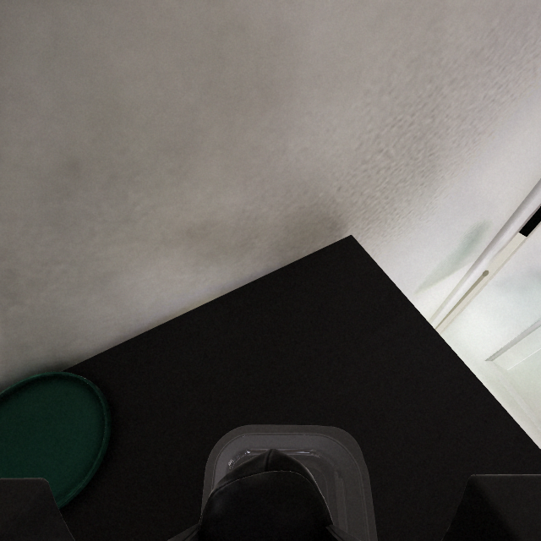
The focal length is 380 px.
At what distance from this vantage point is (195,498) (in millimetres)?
233

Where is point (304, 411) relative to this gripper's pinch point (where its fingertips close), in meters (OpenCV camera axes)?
(0.027, 0.001, 0.124)

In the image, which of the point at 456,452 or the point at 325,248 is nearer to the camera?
the point at 456,452

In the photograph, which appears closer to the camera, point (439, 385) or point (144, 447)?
point (144, 447)

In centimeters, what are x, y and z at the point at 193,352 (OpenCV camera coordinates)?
(-5.7, 6.1, 28.4)

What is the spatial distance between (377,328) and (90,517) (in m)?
0.225

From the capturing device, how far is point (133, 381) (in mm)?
271

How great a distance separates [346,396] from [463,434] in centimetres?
7.9

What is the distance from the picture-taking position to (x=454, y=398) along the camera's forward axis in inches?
10.51

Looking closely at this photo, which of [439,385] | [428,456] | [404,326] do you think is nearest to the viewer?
[428,456]

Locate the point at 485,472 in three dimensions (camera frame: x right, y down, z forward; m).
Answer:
(0.135, 0.127, 0.242)

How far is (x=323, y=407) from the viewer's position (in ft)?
0.862

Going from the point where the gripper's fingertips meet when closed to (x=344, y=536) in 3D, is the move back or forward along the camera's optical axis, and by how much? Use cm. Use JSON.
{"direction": "back", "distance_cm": 2.5}

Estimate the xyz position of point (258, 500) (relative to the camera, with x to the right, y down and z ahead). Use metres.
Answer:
(-0.004, 0.078, 0.131)

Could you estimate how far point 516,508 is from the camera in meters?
0.042

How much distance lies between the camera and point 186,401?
0.866ft

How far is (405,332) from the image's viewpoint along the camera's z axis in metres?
0.294

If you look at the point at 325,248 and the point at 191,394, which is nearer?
the point at 191,394

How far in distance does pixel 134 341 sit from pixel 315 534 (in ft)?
0.658

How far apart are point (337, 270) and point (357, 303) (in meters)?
0.034

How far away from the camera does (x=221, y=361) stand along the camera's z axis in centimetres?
28.0

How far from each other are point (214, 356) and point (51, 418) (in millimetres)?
113

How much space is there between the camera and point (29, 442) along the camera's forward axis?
0.247 metres

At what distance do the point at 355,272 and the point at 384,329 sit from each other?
54 millimetres

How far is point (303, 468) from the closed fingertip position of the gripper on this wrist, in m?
0.027

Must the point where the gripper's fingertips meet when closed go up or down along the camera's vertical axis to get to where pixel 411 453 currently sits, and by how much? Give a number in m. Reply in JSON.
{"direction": "down", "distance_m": 0.023}

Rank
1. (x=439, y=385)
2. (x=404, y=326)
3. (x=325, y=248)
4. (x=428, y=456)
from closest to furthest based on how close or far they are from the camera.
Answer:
(x=428, y=456) → (x=439, y=385) → (x=404, y=326) → (x=325, y=248)
